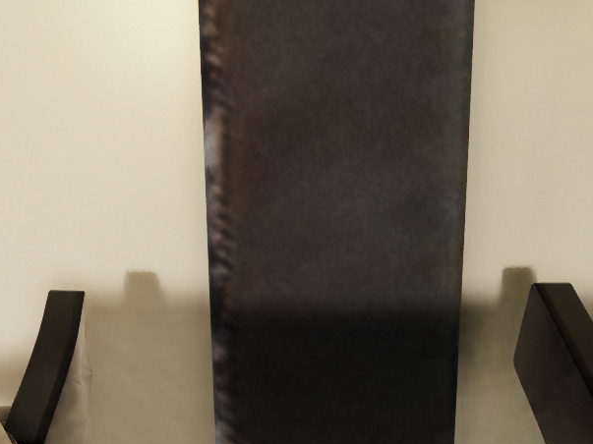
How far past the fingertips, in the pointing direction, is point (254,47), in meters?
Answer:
0.011 meters.
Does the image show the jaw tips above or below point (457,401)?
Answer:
Above.
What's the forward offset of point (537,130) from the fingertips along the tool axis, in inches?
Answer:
1.2 inches.
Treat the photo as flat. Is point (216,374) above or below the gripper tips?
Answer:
Below.
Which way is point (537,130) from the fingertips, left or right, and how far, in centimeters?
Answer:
Right: 5.1 centimeters.
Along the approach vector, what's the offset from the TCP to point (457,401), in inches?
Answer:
0.3 inches.
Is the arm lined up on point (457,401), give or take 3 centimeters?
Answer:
No.
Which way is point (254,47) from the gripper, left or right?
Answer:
Left.
